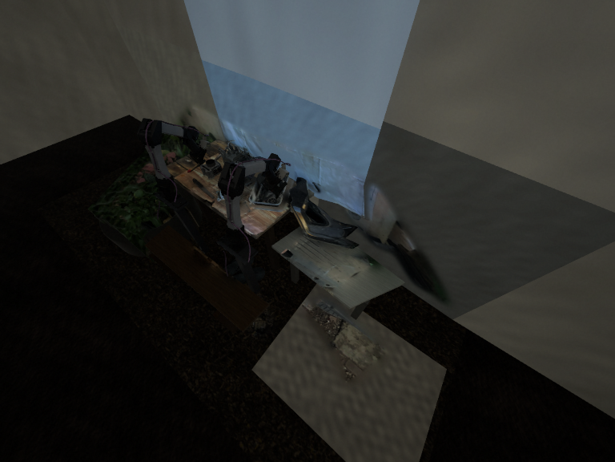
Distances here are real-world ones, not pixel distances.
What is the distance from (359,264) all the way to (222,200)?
95.1 cm

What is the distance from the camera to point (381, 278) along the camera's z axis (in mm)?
1284

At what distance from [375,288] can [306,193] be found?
719 millimetres

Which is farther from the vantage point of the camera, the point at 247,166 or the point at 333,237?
the point at 333,237

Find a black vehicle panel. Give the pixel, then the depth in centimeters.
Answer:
(315, 222), 140.7 centimeters

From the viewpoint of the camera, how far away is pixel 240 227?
110.4 centimetres

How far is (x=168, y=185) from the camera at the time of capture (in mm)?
1316

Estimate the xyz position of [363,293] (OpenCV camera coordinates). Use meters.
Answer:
(0.316, 0.352, 1.232)

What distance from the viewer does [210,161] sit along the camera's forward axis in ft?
5.001

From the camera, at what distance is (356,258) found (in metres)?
1.358

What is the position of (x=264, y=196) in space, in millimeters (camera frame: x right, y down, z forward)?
(-280, -228, 1442)

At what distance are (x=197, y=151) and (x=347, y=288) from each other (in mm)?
1334

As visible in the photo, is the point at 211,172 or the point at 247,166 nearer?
the point at 247,166

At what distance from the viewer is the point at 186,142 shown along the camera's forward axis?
1.419 metres

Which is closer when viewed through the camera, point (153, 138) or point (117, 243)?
point (153, 138)

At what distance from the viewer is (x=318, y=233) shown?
135.6 centimetres

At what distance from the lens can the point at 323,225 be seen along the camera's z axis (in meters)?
1.410

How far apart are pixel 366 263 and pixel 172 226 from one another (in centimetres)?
153.8
